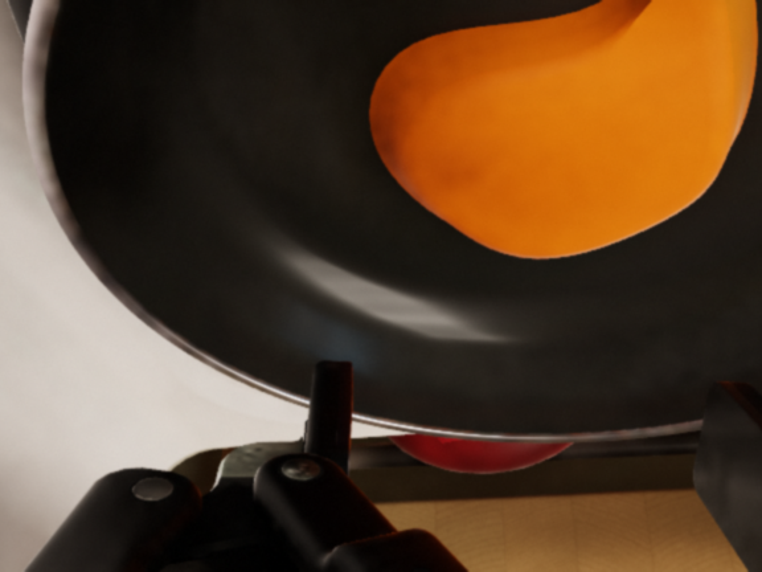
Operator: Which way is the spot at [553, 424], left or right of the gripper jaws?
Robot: right
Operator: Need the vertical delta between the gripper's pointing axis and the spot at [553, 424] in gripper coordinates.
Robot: down: 4.1 cm
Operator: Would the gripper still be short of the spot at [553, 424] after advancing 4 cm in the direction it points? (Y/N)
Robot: Y
